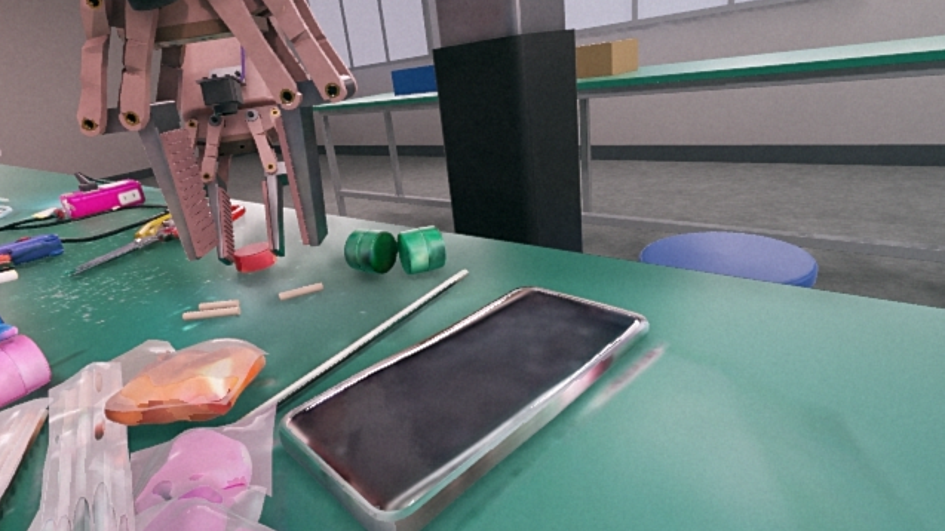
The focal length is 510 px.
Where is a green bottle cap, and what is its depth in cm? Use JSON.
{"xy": [364, 254], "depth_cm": 36.5}
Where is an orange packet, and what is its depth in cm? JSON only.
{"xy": [184, 381], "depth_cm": 22.3}
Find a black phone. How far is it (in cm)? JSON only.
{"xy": [371, 441], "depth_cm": 19.1}
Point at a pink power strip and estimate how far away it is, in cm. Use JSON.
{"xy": [74, 209], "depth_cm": 71.9}
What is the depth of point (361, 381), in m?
0.229
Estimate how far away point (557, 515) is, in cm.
16.3
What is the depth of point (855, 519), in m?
0.148
